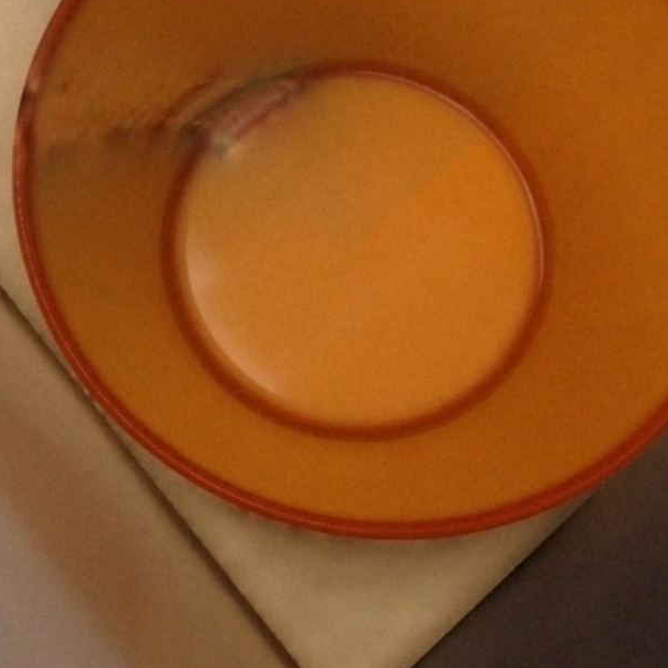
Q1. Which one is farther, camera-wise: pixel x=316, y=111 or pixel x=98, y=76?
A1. pixel x=316, y=111

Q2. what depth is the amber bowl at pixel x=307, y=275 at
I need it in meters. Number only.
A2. 0.126

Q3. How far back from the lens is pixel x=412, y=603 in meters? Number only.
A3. 0.123

